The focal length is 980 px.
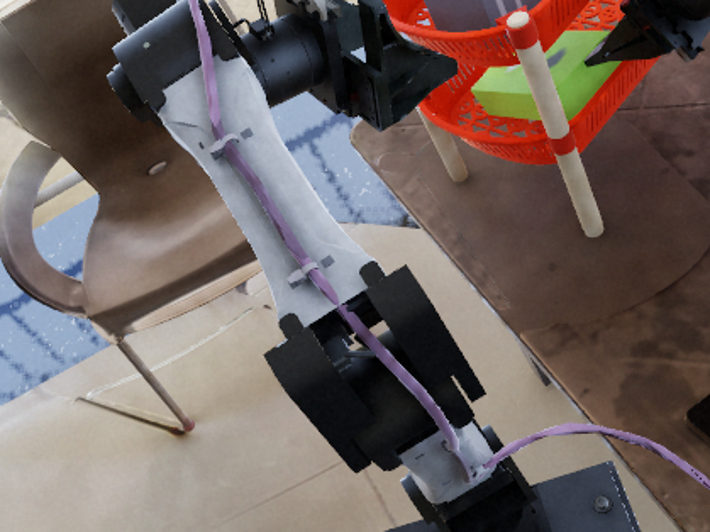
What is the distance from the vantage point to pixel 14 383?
220.0 centimetres

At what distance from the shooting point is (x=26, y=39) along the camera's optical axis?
1726 millimetres

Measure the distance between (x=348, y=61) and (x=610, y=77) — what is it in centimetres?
35.6

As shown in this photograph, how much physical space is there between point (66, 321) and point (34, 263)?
2.124 feet

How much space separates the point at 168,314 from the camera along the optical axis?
66.35 inches

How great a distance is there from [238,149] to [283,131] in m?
1.821

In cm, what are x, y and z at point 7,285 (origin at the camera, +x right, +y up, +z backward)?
(-89.7, -5.0, -243.7)

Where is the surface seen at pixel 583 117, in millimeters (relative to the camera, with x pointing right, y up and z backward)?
(212, 141, -958)

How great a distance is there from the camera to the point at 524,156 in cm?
101.3

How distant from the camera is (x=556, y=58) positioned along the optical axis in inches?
39.49

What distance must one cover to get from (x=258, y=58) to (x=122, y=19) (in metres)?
0.109

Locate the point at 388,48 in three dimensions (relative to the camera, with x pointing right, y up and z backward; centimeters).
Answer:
(2.2, 15.5, -70.3)

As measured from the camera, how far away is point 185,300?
1.670 m

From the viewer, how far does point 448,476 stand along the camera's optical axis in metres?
0.724

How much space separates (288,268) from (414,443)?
0.153m

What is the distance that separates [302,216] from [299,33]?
20.3 cm

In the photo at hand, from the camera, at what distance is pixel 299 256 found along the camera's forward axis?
0.531 m

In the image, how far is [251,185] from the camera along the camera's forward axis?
0.551 m
